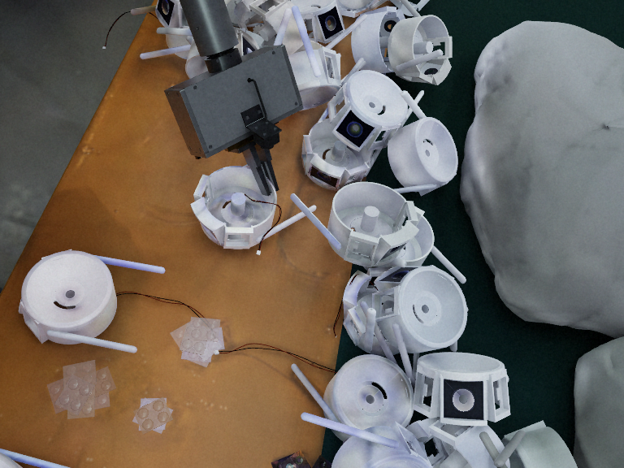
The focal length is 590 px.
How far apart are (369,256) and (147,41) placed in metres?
0.53

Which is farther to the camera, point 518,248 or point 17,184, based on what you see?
point 17,184

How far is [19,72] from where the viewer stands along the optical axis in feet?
5.83

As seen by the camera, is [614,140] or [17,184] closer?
[614,140]

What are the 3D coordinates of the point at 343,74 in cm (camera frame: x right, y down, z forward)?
(5.3, -27.1, 99.7)

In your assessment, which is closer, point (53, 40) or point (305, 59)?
point (305, 59)

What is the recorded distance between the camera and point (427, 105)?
39.43 inches

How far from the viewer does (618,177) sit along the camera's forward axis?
2.591ft

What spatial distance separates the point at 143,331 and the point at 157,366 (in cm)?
4.7

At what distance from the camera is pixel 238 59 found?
687mm

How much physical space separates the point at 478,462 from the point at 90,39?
179.4cm

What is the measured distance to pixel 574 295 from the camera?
739 mm

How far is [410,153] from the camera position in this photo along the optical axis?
80.6 cm

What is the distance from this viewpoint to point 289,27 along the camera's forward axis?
876mm

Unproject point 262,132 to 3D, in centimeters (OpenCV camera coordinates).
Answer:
(-5.9, -12.1, 69.7)

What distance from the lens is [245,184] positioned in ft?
2.62

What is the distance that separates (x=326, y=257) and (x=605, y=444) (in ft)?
1.32
